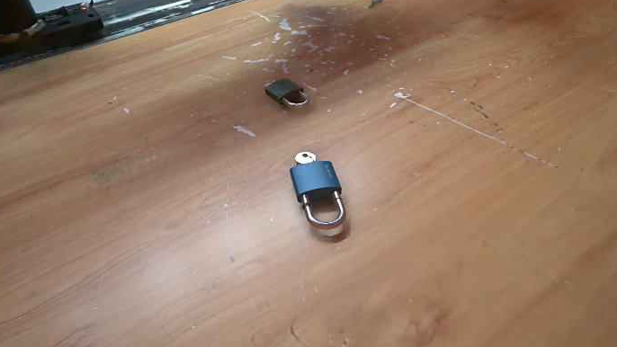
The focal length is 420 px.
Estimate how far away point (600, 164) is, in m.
0.37
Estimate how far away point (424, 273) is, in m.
0.30
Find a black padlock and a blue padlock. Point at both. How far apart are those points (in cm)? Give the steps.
Black padlock: at (281, 87), depth ~ 45.3 cm
Blue padlock: at (321, 173), depth ~ 35.4 cm
Difference across the image ~ 11.0 cm
Depth difference = 45.3 - 35.4 = 9.9 cm
Straight-line distance = sqrt(difference across the image**2 + depth difference**2) = sqrt(11.0**2 + 9.9**2) = 14.8 cm
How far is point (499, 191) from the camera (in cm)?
35.6
